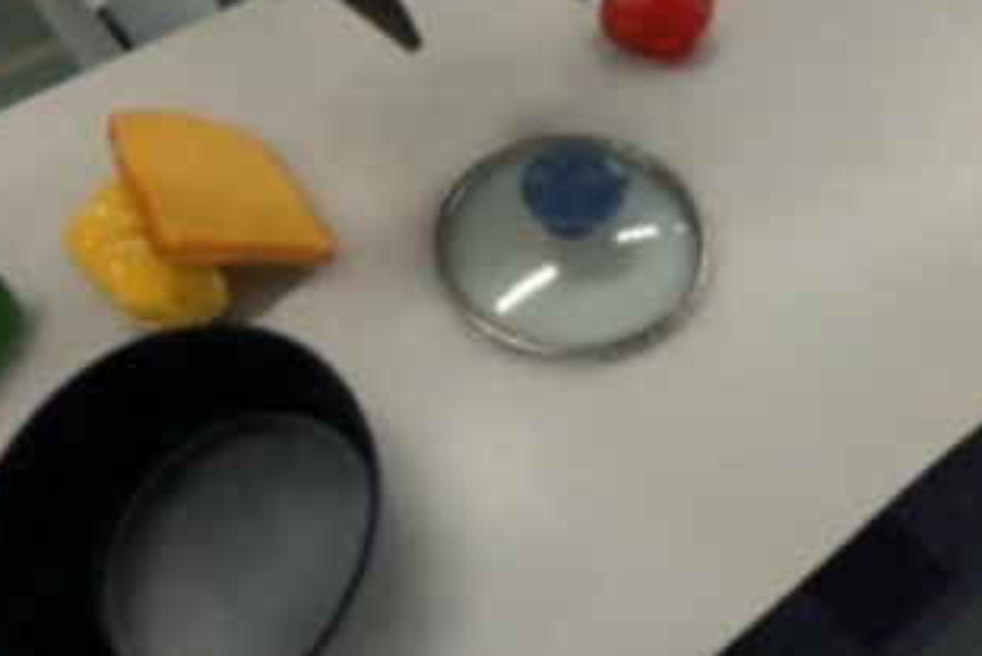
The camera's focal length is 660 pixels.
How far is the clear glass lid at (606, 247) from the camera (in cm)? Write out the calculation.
Actual size ≈ 17.0 cm
Edges: (433, 247), (709, 247)
Size in pixels = 709 - 433 = 276 px
Depth = focal length · actual size / size in pixels = 660 · 17.0 / 276 = 40.7 cm
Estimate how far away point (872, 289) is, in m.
0.39
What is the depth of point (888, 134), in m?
0.45
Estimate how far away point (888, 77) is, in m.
0.48
